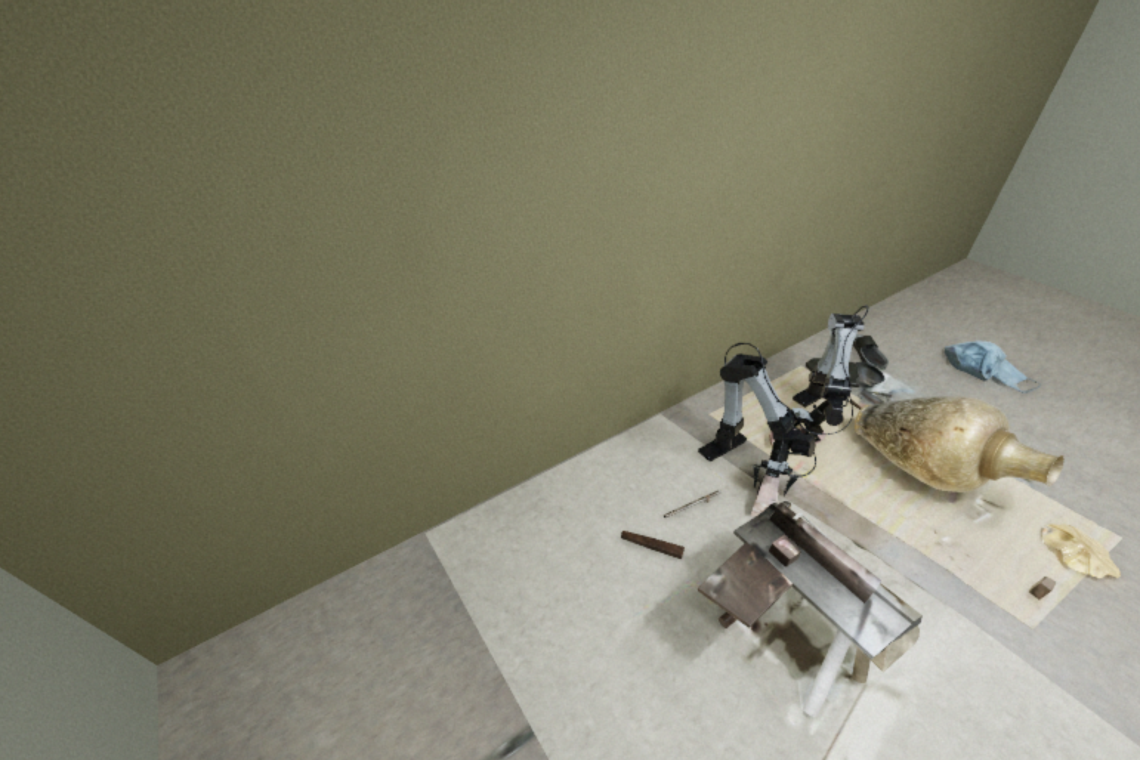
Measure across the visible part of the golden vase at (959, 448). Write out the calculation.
Real size ≈ 31.2 cm
Opposite edges: (959, 396), (959, 492)
Size in pixels = 492 - 396 = 96 px
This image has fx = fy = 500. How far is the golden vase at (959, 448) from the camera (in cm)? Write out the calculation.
Distance from the camera = focal length · real size / size in pixels = 500 · 31.2 / 96 = 162.5 cm
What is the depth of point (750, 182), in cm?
165.8
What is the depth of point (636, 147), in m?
1.358
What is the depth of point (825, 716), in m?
1.288
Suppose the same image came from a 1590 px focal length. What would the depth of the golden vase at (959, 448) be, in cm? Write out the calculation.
Distance from the camera = focal length · real size / size in pixels = 1590 · 31.2 / 96 = 516.8 cm
